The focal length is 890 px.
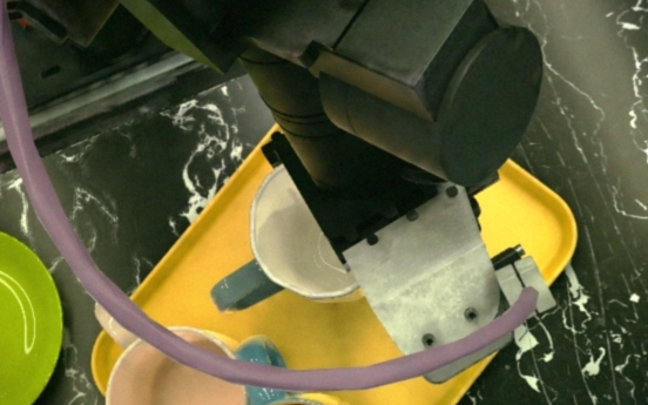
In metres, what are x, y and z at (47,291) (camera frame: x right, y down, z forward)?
(-0.199, 0.064, 0.640)

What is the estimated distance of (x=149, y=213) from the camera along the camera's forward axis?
25.89 inches

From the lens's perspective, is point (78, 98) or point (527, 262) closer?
point (527, 262)

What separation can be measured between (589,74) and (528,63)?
1.204ft

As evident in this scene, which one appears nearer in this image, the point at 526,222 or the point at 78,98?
the point at 526,222

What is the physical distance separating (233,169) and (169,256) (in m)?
0.080

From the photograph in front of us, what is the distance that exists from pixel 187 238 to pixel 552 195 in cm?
25.8

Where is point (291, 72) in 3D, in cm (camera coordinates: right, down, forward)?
(-1.2, -4.9, 33.4)

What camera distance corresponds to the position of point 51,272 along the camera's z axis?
657mm

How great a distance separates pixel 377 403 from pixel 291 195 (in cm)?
16.6

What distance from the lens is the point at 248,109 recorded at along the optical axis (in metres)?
0.664

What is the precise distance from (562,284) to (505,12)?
20.4cm

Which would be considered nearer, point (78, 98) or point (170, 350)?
point (170, 350)

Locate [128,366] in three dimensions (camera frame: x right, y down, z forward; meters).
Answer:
(-0.123, 0.104, 0.561)

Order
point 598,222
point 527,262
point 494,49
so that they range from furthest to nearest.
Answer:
point 598,222
point 527,262
point 494,49

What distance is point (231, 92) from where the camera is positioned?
2.192ft

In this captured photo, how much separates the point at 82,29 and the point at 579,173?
1.150 feet

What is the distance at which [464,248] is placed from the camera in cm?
35.2

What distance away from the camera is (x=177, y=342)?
255mm

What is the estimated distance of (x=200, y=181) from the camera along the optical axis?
658mm

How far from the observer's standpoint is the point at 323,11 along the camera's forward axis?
29.1cm

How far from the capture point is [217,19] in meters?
0.291

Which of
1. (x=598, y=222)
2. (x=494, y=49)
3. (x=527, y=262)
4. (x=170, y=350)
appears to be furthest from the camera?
(x=598, y=222)
